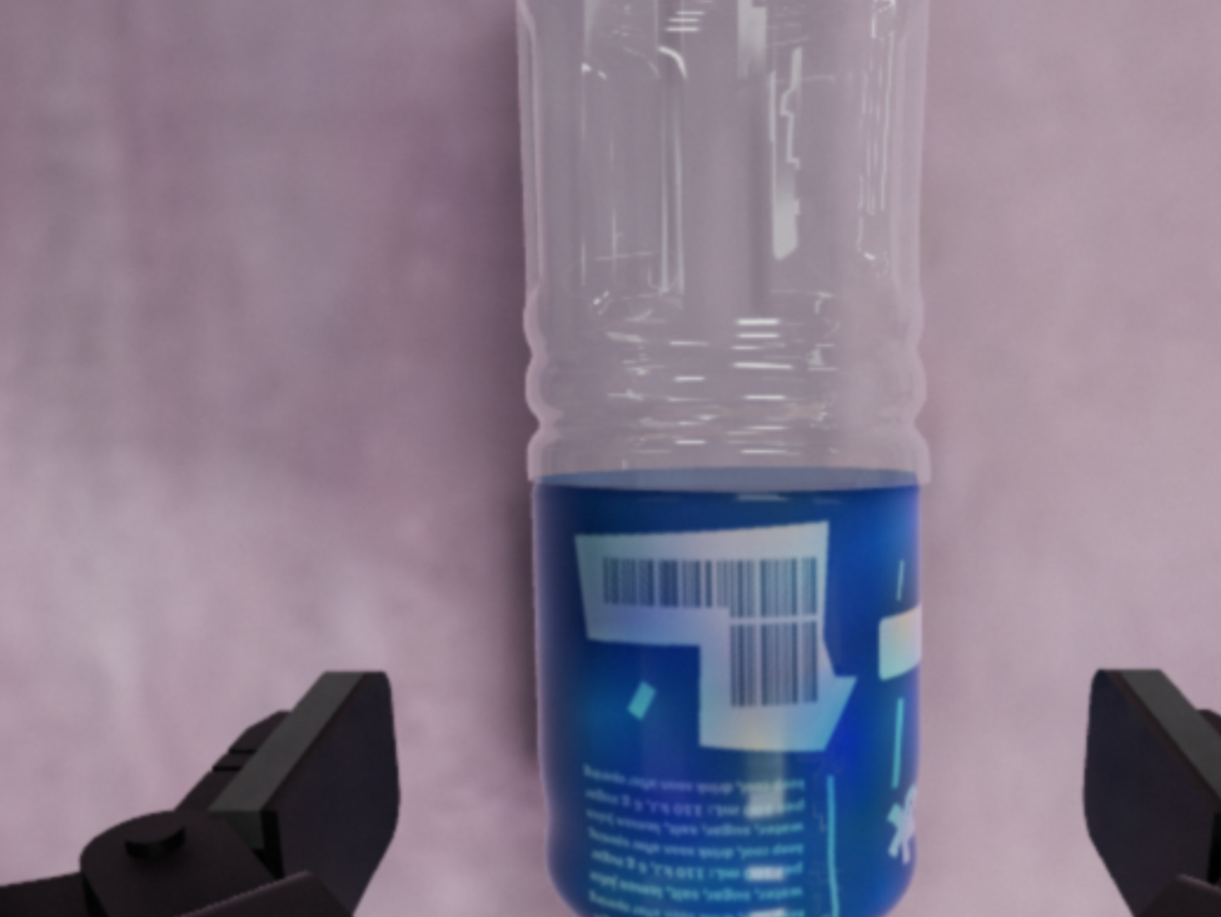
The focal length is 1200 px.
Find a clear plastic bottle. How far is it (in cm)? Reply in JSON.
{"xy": [722, 140], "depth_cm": 16.2}
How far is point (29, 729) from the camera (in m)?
0.237
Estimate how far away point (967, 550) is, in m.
0.228
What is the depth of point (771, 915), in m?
0.171
